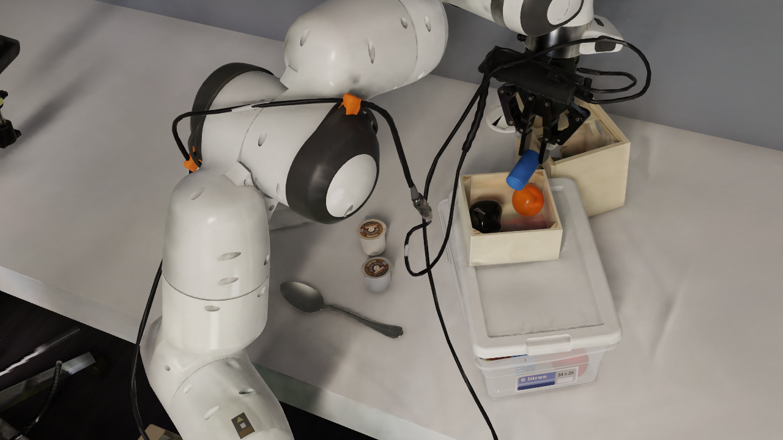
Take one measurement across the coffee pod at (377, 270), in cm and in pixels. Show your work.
Physical span ~ 5.7 cm
Edges: (372, 257), (385, 290)
Span in pixels = sqrt((385 - 372)**2 + (290 - 257)**2) = 35 px
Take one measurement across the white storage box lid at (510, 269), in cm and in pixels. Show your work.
Physical span ~ 20.5 cm
Edges: (459, 277), (599, 256)
Span in pixels = sqrt((599 - 459)**2 + (277 - 256)**2) = 142 px
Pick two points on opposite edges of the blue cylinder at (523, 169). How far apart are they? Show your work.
Physical span ~ 6.4 cm
Edges: (511, 188), (536, 151)
Span in pixels = sqrt((536 - 511)**2 + (188 - 151)**2) = 45 px
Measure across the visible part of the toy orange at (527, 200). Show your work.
Physical span ~ 4.9 cm
Edges: (513, 208), (542, 193)
Span in pixels = sqrt((542 - 513)**2 + (208 - 193)**2) = 33 px
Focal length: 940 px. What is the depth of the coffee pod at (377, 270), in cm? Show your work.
Depth = focal length * physical span / span in pixels = 940 * 5.7 / 35 = 153.1 cm
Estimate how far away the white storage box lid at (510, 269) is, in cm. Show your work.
Depth = focal length * physical span / span in pixels = 940 * 20.5 / 142 = 135.7 cm
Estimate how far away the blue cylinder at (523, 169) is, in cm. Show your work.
Depth = focal length * physical span / span in pixels = 940 * 6.4 / 45 = 133.7 cm
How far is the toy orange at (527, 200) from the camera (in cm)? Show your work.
Depth = focal length * physical span / span in pixels = 940 * 4.9 / 33 = 139.6 cm
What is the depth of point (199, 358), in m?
1.056
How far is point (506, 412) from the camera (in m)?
1.343
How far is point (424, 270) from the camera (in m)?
1.207
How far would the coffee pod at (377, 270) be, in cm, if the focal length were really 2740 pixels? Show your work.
Depth = focal length * physical span / span in pixels = 2740 * 5.7 / 35 = 446.2 cm
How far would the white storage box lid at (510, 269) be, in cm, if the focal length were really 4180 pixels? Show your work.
Depth = focal length * physical span / span in pixels = 4180 * 20.5 / 142 = 603.5 cm
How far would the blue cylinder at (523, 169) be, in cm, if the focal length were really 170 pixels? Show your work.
Depth = focal length * physical span / span in pixels = 170 * 6.4 / 45 = 24.2 cm
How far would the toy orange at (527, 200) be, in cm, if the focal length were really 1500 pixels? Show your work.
Depth = focal length * physical span / span in pixels = 1500 * 4.9 / 33 = 222.7 cm
